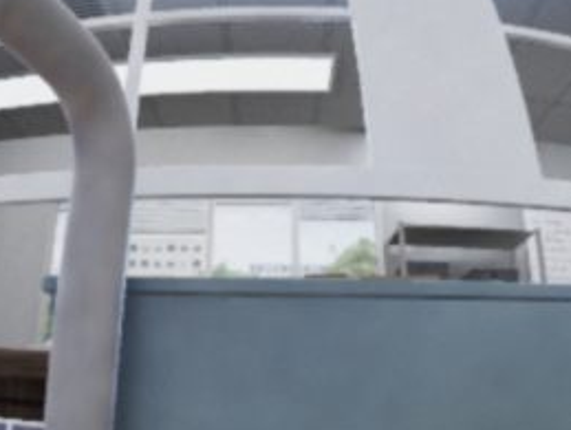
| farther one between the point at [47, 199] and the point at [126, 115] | the point at [47, 199] |
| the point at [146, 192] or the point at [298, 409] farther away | the point at [146, 192] |
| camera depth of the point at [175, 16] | 31.1 centimeters |
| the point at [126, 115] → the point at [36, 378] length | 25.5 centimeters |
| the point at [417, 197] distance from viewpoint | 26.9 centimeters |
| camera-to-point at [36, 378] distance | 34.5 centimeters |
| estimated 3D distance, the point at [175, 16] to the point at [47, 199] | 14.2 centimeters |
